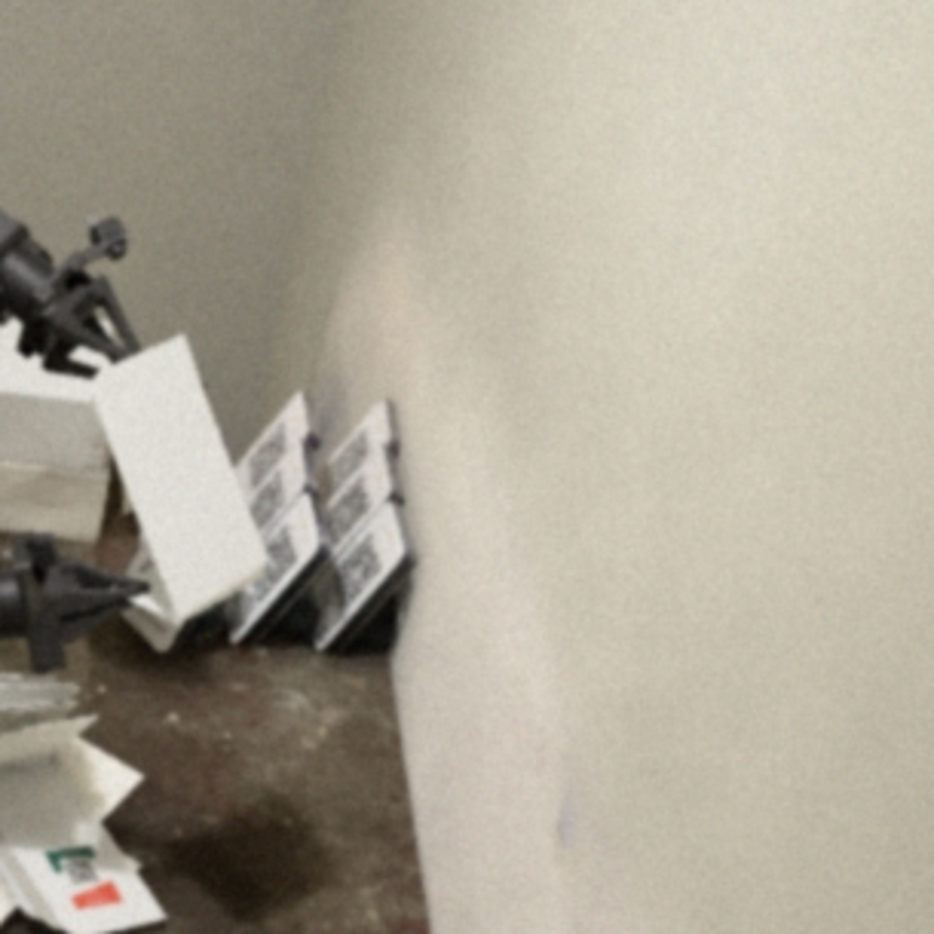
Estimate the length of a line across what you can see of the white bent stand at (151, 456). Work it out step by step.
Physical size ≈ 20.3 cm
Edges: (117, 364), (208, 605)
Apparent size = √((208 − 117)² + (605 − 364)²) = 258 px
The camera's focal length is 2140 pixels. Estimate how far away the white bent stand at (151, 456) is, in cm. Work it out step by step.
Distance from the camera = focal length × physical size ÷ apparent size = 2140 × 20.3 ÷ 258 = 168.4 cm
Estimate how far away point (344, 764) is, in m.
2.052
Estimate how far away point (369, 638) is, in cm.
218.5
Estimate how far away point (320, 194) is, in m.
3.105
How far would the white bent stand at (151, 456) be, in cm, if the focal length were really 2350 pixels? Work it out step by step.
Distance from the camera = focal length × physical size ÷ apparent size = 2350 × 20.3 ÷ 258 = 184.9 cm
